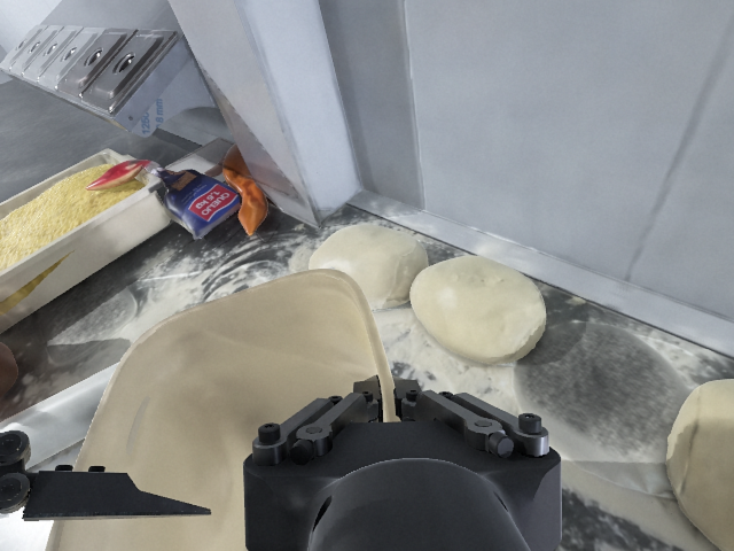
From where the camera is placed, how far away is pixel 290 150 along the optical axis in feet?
2.004

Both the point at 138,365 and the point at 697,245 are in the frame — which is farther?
the point at 697,245

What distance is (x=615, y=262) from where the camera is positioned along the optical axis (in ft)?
1.637

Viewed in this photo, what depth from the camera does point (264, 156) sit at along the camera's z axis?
26.91 inches

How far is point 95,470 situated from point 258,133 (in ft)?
1.959

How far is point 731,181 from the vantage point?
0.361 m

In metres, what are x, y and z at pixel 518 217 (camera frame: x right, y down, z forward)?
(0.223, -0.085, 0.559)

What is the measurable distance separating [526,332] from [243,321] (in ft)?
1.073

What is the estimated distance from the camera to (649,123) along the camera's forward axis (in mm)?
375

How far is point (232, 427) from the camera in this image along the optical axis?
320 mm

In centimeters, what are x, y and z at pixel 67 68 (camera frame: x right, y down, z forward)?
(-62.6, -43.2, 79.6)

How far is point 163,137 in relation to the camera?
1.207 metres

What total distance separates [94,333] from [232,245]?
0.888 ft

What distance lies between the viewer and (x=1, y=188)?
1.177 meters

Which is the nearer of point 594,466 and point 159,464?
point 159,464

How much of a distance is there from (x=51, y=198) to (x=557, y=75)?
3.242 feet

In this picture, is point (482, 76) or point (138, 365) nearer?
point (138, 365)
